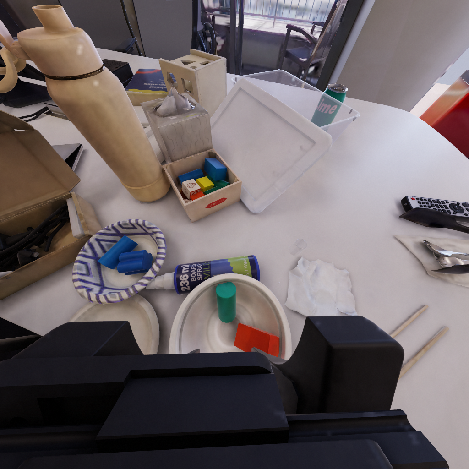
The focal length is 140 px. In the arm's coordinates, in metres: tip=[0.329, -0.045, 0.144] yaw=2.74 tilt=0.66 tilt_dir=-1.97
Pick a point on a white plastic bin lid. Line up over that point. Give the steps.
White plastic bin lid: at (253, 140)
Going straight down, the gripper lands at: (227, 333)
Offset right in the picture: about 0.065 m
Offset up in the picture: about 0.400 m
Picture right, in the arm's axes = (cos(yaw), sin(yaw)) = (cos(2.74), sin(2.74)) = (-0.920, 0.391)
Picture up, in the arm's axes = (-sin(yaw), cos(yaw)) = (-0.391, -0.920)
Move = offset right * picture right + offset up * picture up = 0.065 * (-0.920, 0.391) + 0.400 * (-0.391, -0.920) = (-0.216, -0.343) m
Target = tip + move = (0.329, -0.045) + (-0.216, -0.343) = (0.113, -0.388) m
Distance to move = sqrt((-0.216)^2 + (-0.343)^2) = 0.405 m
Lined up to begin with (within 0.02 m)? 0.405 >= 0.02, so no
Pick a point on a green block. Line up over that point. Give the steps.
Green block: at (228, 315)
Going straight down, the gripper lands at: (227, 333)
Offset right in the picture: about 0.002 m
Offset up in the picture: about 0.026 m
Picture right, in the arm's axes = (cos(yaw), sin(yaw)) = (cos(2.74), sin(2.74)) = (-0.920, 0.391)
Picture up, in the arm's axes = (-sin(yaw), cos(yaw)) = (-0.391, -0.920)
Move = offset right * picture right + offset up * picture up = 0.002 * (-0.920, 0.391) + 0.026 * (-0.391, -0.920) = (-0.012, -0.023) m
Target = tip + move = (0.329, -0.045) + (-0.012, -0.023) = (0.317, -0.068) m
Distance to move = sqrt((-0.012)^2 + (-0.023)^2) = 0.026 m
Lined up to begin with (within 0.02 m)? 0.026 >= 0.02, so no
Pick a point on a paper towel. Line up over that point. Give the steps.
Paper towel: at (318, 294)
Going straight down, the gripper lands at: (227, 333)
Offset right in the picture: about 0.163 m
Offset up in the picture: about 0.053 m
Picture right, in the arm's axes = (cos(yaw), sin(yaw)) = (cos(2.74), sin(2.74)) = (-0.920, 0.391)
Picture up, in the arm's axes = (-sin(yaw), cos(yaw)) = (-0.391, -0.920)
Move = offset right * picture right + offset up * picture up = 0.163 * (-0.920, 0.391) + 0.053 * (-0.391, -0.920) = (-0.171, 0.015) m
Target = tip + move = (0.329, -0.045) + (-0.171, 0.015) = (0.158, -0.030) m
Distance to move = sqrt((-0.171)^2 + 0.015^2) = 0.172 m
Lined up to begin with (within 0.02 m)? 0.172 >= 0.02, so no
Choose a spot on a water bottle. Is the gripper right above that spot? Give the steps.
Water bottle: at (100, 110)
Going straight down, the gripper lands at: (227, 333)
Offset right in the picture: about -0.169 m
Offset up in the picture: about 0.277 m
Picture right, in the arm's axes = (cos(yaw), sin(yaw)) = (cos(2.74), sin(2.74)) = (-0.920, 0.391)
Picture up, in the arm's axes = (-sin(yaw), cos(yaw)) = (-0.391, -0.920)
Move = offset right * picture right + offset up * picture up = -0.169 * (-0.920, 0.391) + 0.277 * (-0.391, -0.920) = (0.047, -0.321) m
Target = tip + move = (0.329, -0.045) + (0.047, -0.321) = (0.376, -0.366) m
Distance to move = sqrt(0.047^2 + (-0.321)^2) = 0.324 m
Lined up (within 0.02 m)? 0.324 >= 0.02, so no
